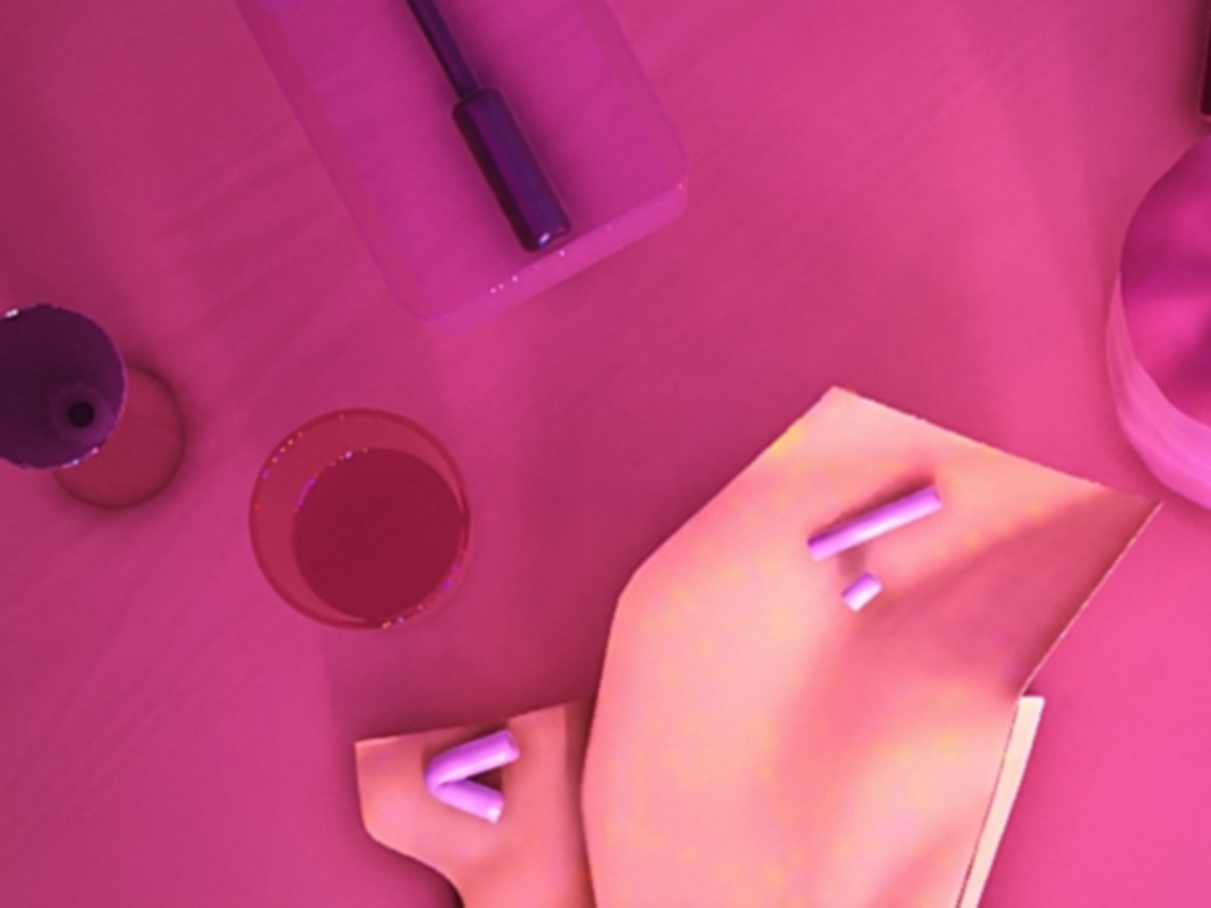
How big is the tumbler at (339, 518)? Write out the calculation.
Actual size ≈ 6.8 cm
Endpoints: (248, 518), (472, 518)
Size in pixels = 472 - 248 = 224 px
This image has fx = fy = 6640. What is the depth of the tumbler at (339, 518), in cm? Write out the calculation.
Depth = focal length × actual size / size in pixels = 6640 × 6.8 / 224 = 201.6 cm
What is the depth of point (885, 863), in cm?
202.8
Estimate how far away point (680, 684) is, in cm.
202.2
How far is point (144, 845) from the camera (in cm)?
208.9
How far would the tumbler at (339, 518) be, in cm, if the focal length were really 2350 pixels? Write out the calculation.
Depth = focal length × actual size / size in pixels = 2350 × 6.8 / 224 = 71.3 cm
